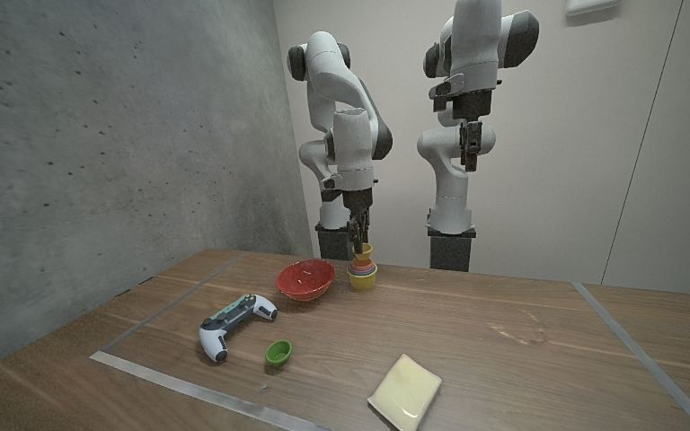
Q1. Q: distance between the green stacking cup at [280, 354] and the red bowl at [297, 277]? Answer in cm.
A1. 24.2cm

Q2. How far back from the lens is the red bowl at [297, 277]? Answer in cm.
A2. 68.1cm

Q3. Which is nearer to the camera, would you say: the green stacking cup at [280, 354] or point [205, 116]?
A3. the green stacking cup at [280, 354]

Q4. Point [474, 347] or point [146, 184], farther from camera?
A4. point [146, 184]

Q5. Please give distance of point [205, 116] from point [41, 140]. Answer in cm.
A5. 50.6cm

Q6. From this vantage point, how far off is point [41, 140]? Answer in cm.
A6. 57.2cm

Q7. I'd like the distance from the camera to point [53, 228]. Answer in cm.
A7. 59.2cm

